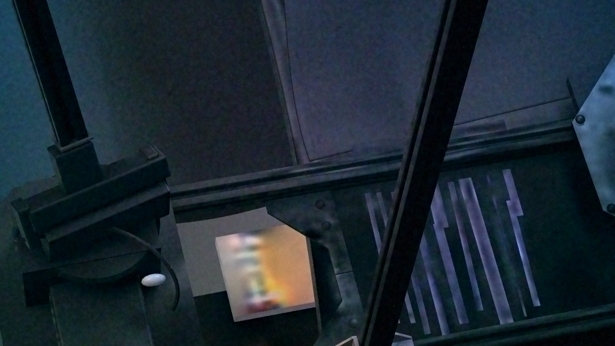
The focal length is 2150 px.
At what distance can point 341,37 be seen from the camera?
1.854 meters

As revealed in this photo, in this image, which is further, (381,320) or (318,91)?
(318,91)

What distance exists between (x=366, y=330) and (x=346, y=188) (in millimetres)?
178

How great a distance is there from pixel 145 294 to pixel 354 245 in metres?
0.182

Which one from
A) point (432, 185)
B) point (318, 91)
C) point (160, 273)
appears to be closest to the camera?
point (432, 185)

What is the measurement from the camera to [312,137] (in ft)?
5.925

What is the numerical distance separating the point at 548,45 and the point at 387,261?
16.42 inches

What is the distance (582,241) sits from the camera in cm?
178.0

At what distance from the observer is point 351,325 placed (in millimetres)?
1725

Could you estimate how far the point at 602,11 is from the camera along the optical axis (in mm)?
1885

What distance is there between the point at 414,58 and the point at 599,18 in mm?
171

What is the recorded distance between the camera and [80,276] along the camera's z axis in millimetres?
1634

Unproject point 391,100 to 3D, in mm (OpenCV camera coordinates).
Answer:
(71, -62, 1828)

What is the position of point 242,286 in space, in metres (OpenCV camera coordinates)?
(-0.059, 0.103, 1.960)

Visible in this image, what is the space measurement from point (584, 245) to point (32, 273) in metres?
0.462

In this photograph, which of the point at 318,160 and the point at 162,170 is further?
the point at 318,160

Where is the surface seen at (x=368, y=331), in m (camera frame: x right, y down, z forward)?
(0.046, 0.120, 1.629)

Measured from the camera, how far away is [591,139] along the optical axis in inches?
70.55

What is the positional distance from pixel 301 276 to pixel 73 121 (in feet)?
1.432

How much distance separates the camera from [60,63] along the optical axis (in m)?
1.567

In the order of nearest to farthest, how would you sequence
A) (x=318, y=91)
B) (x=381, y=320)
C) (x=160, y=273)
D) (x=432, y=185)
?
1. (x=432, y=185)
2. (x=381, y=320)
3. (x=160, y=273)
4. (x=318, y=91)

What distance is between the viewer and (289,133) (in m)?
1.823

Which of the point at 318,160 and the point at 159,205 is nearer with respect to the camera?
the point at 159,205
